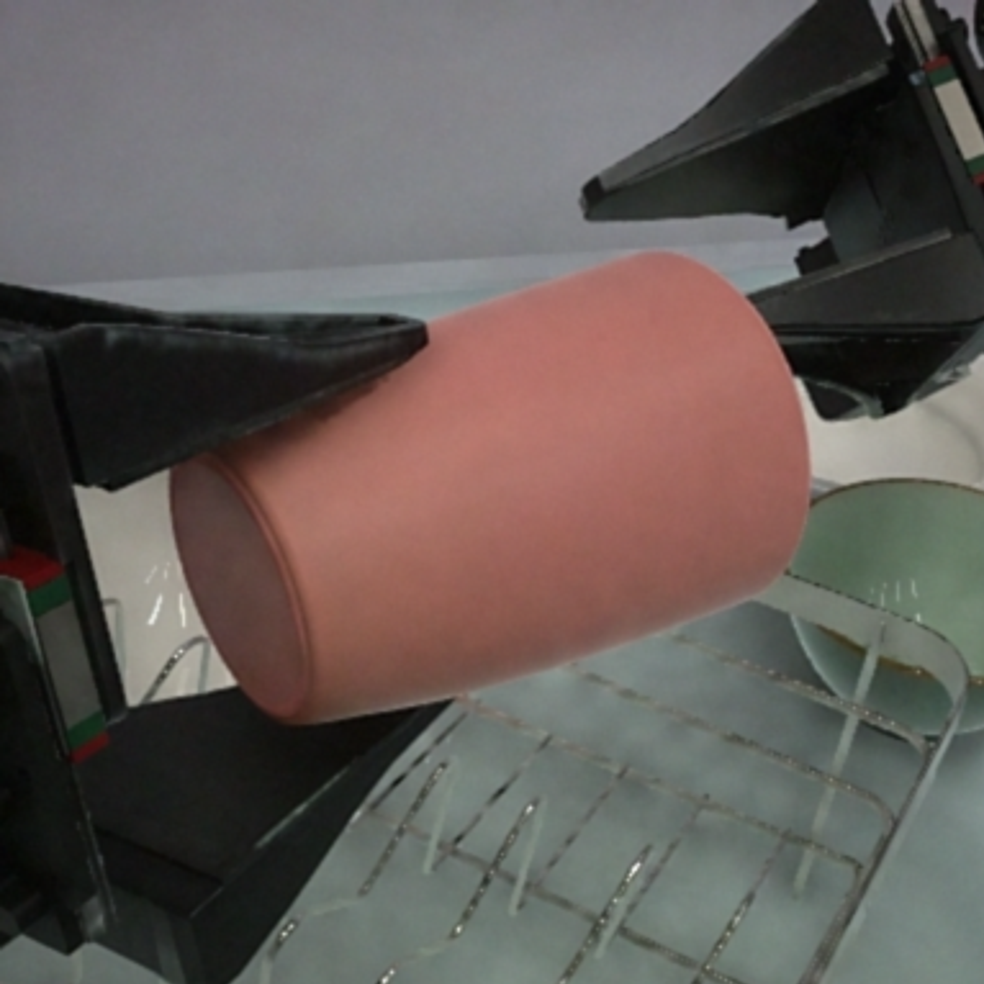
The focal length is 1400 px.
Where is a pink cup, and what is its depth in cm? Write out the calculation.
Position in the image: (556, 474)
Edges: (190, 595), (798, 392)
Size in pixels = √((798 - 190)² + (595 - 392)²) = 641 px
Actual size ≈ 12.0 cm
Depth = focal length × actual size / size in pixels = 1400 × 12.0 / 641 = 26.2 cm
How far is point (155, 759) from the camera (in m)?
0.264
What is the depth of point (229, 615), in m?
0.254
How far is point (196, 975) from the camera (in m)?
0.241
